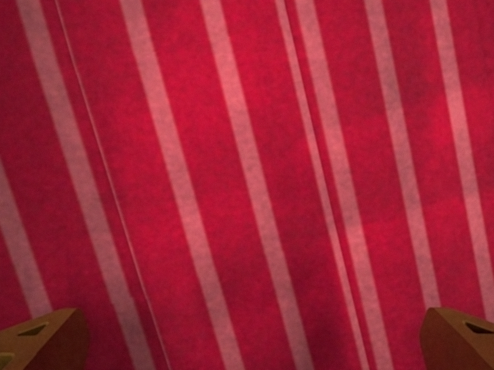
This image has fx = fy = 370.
1. How far do the arm's fingertips sit from the point at column 20, row 204 in cm?
Roughly 8.5cm
2. How far do the arm's fingertips sit from the point at column 414, row 248 in cm?
Roughly 8.0cm
3. How far do the arm's fingertips sit from the point at column 26, row 142 in cm?
Roughly 9.2cm
